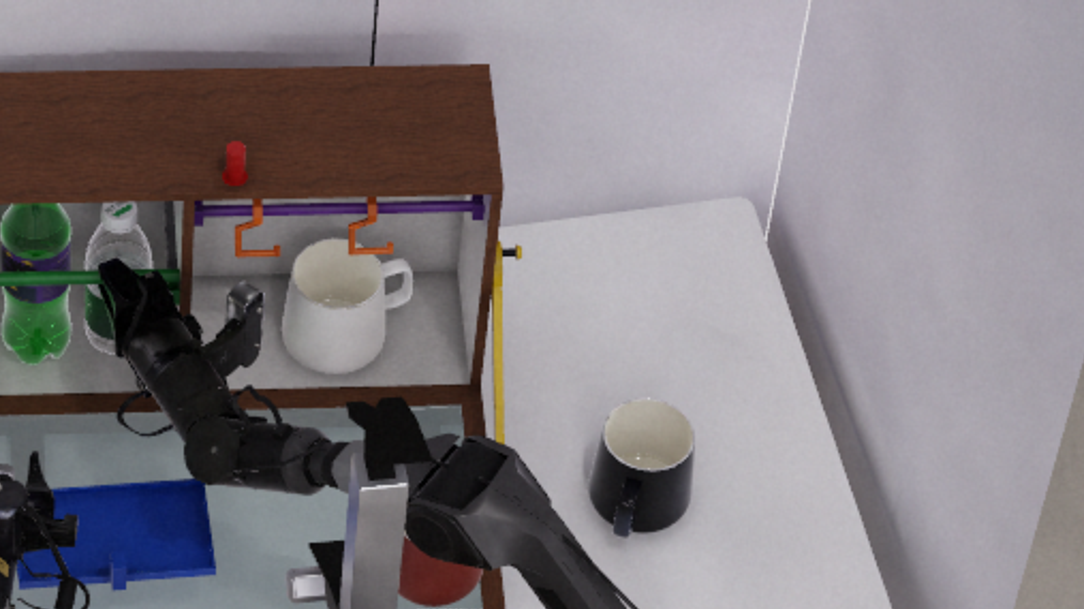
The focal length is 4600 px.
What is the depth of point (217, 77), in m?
4.005
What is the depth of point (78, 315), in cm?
418.6
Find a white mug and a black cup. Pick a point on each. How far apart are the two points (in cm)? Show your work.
White mug: at (334, 285), depth ≈ 419.8 cm
Black cup: at (653, 447), depth ≈ 418.8 cm
Difference across the image ≈ 32.6 cm
Depth difference = 419.8 - 418.8 = 1.0 cm
Distance = sqrt(difference across the image^2 + depth difference^2) = sqrt(32.6^2 + 1.0^2) = 32.6 cm
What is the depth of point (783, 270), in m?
4.430
